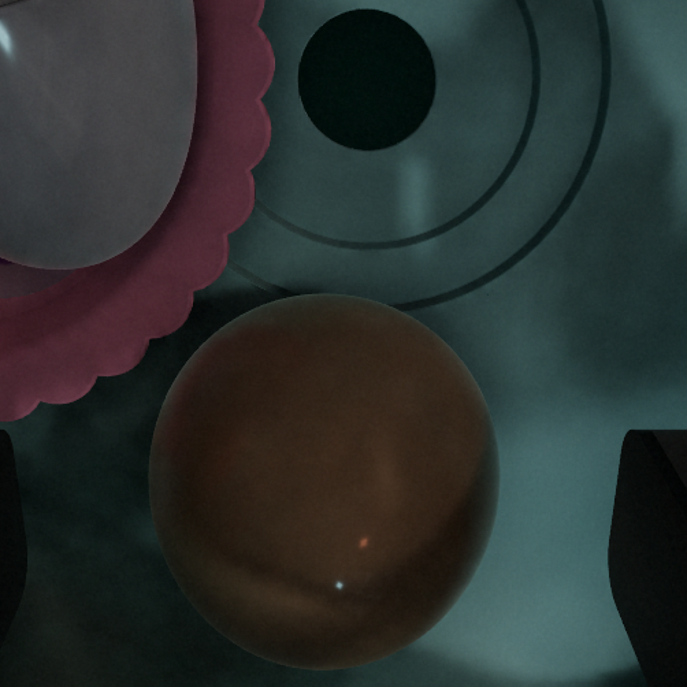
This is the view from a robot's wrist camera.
Prompt: Across, is the brown egg at (371, 491) bigger than 55 mm?
Response: no

